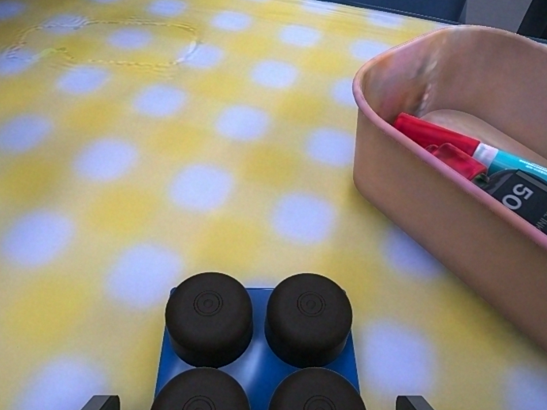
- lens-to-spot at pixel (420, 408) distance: 12.4 cm
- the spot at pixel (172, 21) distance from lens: 33.0 cm
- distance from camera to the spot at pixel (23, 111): 25.3 cm
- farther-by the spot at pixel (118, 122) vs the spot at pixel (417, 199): 6.4 cm
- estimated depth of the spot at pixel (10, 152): 23.1 cm
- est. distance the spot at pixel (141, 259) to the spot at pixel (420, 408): 12.5 cm
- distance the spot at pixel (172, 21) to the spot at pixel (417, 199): 23.9 cm
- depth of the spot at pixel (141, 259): 19.1 cm
